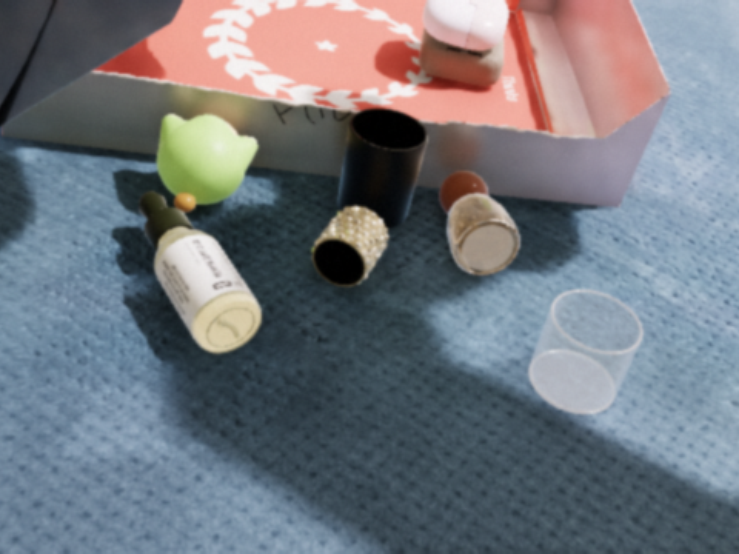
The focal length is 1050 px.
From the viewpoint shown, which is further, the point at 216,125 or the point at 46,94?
the point at 216,125

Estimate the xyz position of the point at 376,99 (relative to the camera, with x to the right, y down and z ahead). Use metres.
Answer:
(0.004, -0.097, 0.571)

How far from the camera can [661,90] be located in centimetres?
49.9

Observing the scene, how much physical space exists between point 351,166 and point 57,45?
0.876 ft

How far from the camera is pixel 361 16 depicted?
647 millimetres

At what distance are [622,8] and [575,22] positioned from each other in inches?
3.13

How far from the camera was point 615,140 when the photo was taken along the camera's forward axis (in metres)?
0.50

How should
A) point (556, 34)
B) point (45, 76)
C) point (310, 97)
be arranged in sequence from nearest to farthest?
1. point (45, 76)
2. point (310, 97)
3. point (556, 34)

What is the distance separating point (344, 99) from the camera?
565 millimetres

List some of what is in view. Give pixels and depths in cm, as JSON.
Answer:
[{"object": "green toy", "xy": [216, 165], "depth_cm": 45.2}, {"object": "studded cylinder", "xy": [331, 259], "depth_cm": 45.4}, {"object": "clear container", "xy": [567, 356], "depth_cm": 39.7}, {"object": "black cup", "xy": [394, 137], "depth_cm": 48.9}, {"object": "speckled glass container", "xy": [485, 230], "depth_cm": 45.5}, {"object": "small glass bottle", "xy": [196, 279], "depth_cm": 39.7}]

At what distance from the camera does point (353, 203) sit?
1.569ft

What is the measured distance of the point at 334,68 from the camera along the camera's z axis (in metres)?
0.59

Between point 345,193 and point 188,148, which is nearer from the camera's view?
point 188,148

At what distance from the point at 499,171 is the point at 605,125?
0.09m

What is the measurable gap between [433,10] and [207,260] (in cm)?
24.5

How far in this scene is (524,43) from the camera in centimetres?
65.8

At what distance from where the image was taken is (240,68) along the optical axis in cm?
57.1

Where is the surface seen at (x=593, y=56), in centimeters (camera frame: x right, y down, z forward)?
(13.1, -12.9, 60.7)
